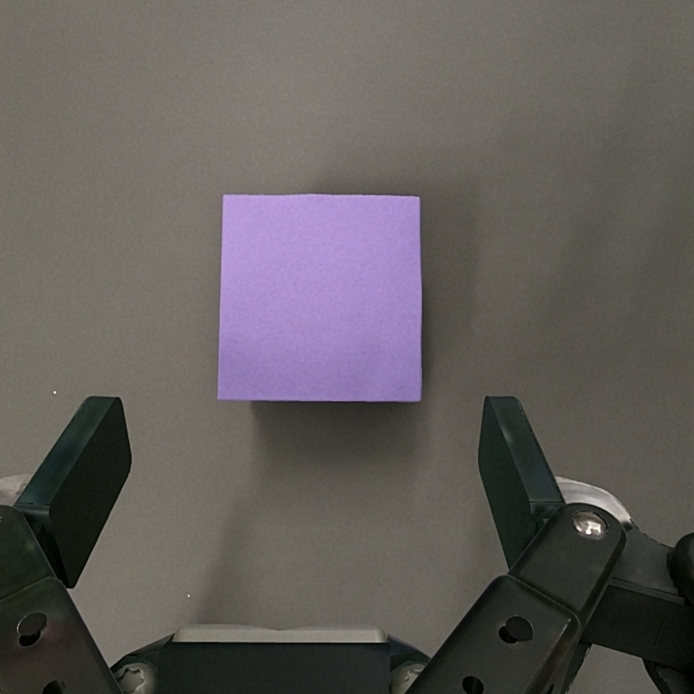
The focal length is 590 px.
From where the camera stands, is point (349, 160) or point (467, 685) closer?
point (467, 685)

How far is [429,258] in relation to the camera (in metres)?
0.238

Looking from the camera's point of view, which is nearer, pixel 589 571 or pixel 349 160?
pixel 589 571

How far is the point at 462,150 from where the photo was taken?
0.794ft

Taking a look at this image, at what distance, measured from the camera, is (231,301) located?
0.177 meters

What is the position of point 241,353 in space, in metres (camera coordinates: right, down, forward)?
(-0.031, 0.002, 0.175)

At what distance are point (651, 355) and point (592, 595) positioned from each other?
0.174 m

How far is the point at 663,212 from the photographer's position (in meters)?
0.240

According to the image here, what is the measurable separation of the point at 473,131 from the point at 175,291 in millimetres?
138

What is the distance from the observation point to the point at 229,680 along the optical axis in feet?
0.253

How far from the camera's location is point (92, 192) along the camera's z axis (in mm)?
240

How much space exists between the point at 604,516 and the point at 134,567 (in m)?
0.187

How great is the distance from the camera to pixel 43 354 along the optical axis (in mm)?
234

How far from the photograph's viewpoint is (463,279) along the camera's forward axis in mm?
237

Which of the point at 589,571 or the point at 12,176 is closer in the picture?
the point at 589,571

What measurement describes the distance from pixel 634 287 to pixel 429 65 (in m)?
0.124

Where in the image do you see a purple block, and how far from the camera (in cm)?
(347, 265), 17.8 cm

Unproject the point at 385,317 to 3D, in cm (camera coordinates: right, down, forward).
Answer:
(1.1, -0.9, 17.7)
